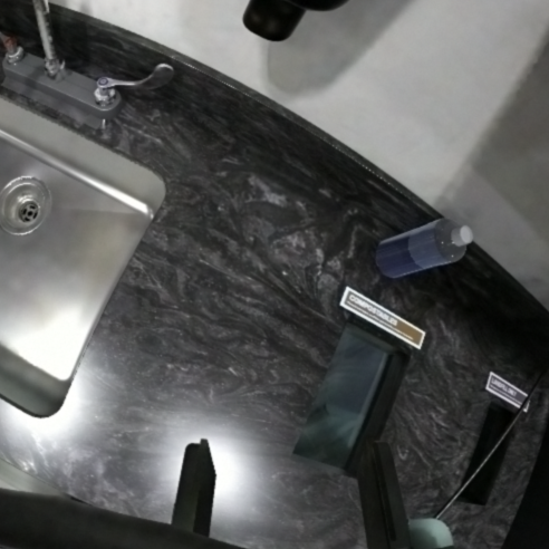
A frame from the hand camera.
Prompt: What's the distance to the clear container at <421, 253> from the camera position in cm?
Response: around 49.3 cm

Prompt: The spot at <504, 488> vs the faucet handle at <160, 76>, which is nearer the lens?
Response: the faucet handle at <160, 76>

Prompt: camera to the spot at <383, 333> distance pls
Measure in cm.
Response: around 58.3 cm

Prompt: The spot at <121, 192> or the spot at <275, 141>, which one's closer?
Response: the spot at <275, 141>

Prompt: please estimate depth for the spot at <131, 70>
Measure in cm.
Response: around 48.3 cm

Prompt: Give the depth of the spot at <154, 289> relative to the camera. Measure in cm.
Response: around 47.8 cm

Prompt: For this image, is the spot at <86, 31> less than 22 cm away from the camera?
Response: no

